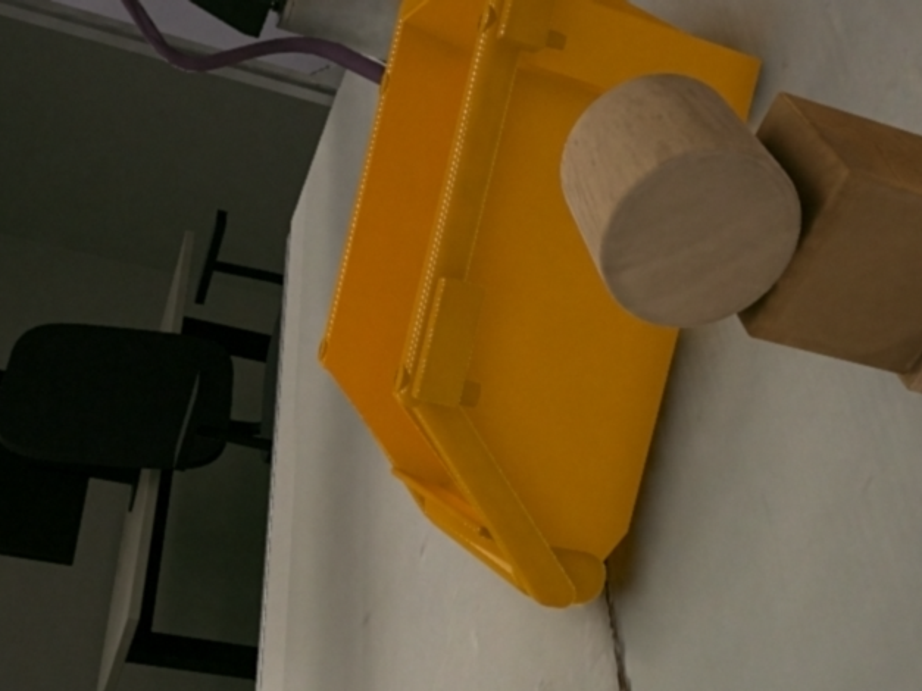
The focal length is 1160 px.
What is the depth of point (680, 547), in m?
0.307
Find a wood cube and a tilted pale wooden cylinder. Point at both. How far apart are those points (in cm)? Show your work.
Wood cube: at (891, 222), depth ≈ 17.0 cm
Tilted pale wooden cylinder: at (696, 180), depth ≈ 16.3 cm
Offset in the image plane ≈ 3.1 cm
Depth offset = 17.0 − 16.3 = 0.7 cm
Straight-line distance = √(offset in the image plane² + depth offset²) = √(3.1² + 0.7²) = 3.2 cm
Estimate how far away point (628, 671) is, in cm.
32.1
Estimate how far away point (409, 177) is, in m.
0.403
